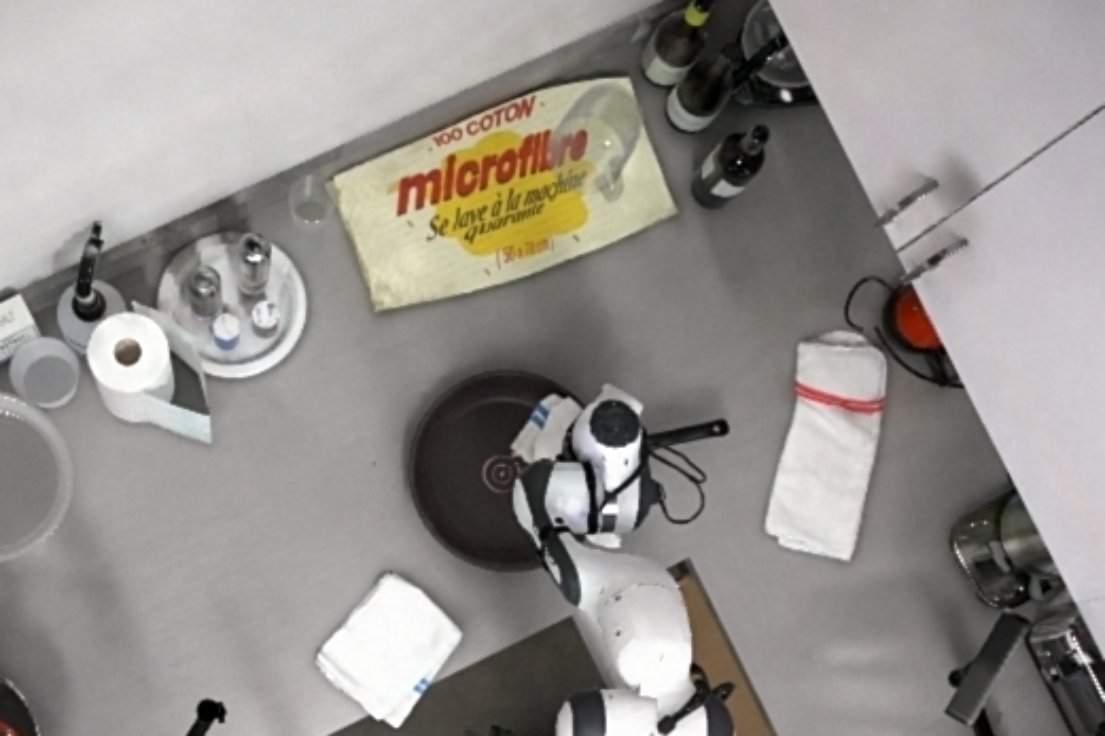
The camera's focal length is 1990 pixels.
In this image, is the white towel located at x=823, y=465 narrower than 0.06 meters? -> No.
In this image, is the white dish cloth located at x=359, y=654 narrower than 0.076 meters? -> No.
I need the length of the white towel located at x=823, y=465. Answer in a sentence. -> I'd put the white towel located at x=823, y=465 at 0.36 meters.
